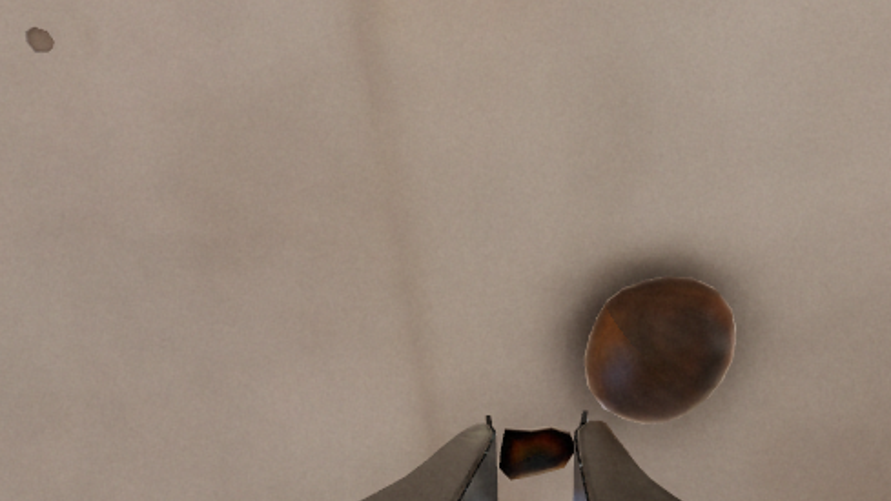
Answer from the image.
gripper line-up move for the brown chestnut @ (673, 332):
0.9 inches right and 0.4 inches up
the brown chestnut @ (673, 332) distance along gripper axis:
1.0 inches
